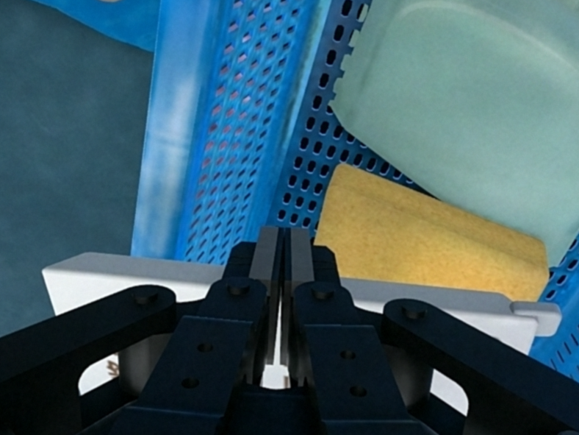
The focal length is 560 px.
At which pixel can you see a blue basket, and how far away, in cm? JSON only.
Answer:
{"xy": [187, 213], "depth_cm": 21.6}

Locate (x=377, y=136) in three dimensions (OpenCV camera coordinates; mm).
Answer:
(43, -40, 274)

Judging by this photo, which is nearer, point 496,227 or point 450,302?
point 450,302

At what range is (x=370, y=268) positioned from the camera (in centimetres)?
29.0

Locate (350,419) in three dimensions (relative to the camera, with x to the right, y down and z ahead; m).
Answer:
(0.008, 0.026, 0.073)

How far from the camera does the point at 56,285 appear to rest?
0.564 ft

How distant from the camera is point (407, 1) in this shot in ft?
0.724

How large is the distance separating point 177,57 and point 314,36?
10.7cm

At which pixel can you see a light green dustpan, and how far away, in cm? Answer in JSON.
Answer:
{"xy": [478, 51], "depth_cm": 22.5}

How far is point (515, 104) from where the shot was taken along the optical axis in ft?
0.776

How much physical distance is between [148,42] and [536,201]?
205 mm

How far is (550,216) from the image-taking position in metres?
0.275

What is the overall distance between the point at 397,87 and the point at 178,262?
0.132 metres

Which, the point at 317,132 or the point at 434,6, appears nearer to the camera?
the point at 434,6

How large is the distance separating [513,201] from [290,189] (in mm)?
115

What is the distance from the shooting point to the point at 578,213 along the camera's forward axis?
0.268 metres

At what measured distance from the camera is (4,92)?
31.1 centimetres

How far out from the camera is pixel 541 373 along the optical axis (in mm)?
94

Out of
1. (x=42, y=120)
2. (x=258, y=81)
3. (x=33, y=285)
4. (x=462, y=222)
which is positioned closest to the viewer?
(x=258, y=81)
